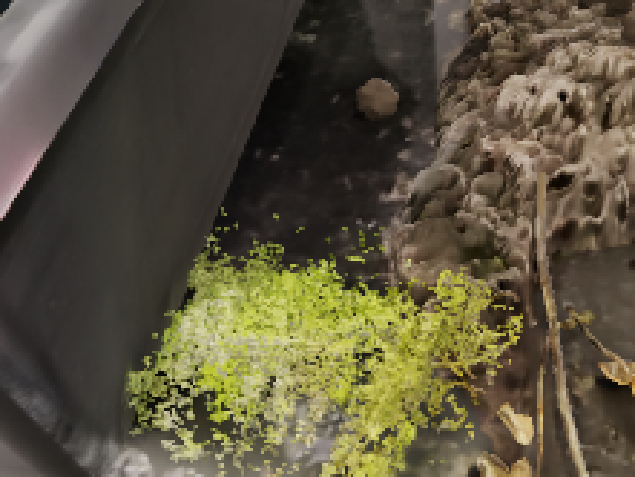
**Of the two, the light green leafy plant located at x=268, y=340 and point x=619, y=119, which is closest to the camera?
(a) the light green leafy plant located at x=268, y=340
(b) point x=619, y=119**
a

**How far is point x=130, y=314 from me, looking through this camera?
(a) 197 millimetres
(b) 106 millimetres
(c) 364 millimetres**
c

**Let me know whether point x=581, y=53 is farther from the camera than 1000 millimetres.
(a) No
(b) Yes**
a

**Assess if point x=139, y=323 is at a larger distance from the camera than point x=285, y=153.
(a) Yes
(b) No**
b

**Estimate the distance from the camera to point x=70, y=277.
(a) 304 millimetres
(b) 63 millimetres
(c) 138 millimetres**
a

**How distant is point x=619, y=119 from the light green leafy plant located at x=268, y=340?
(a) 213 millimetres
(b) 66 millimetres
(c) 118 millimetres
(d) 37 millimetres**
a

**distance from point x=285, y=153 to point x=139, y=323?
(a) 93 millimetres
(b) 161 millimetres**
b

**Depth reading at point x=248, y=116?
(a) 166 millimetres
(b) 288 millimetres
(c) 501 millimetres
(d) 871 millimetres**
c

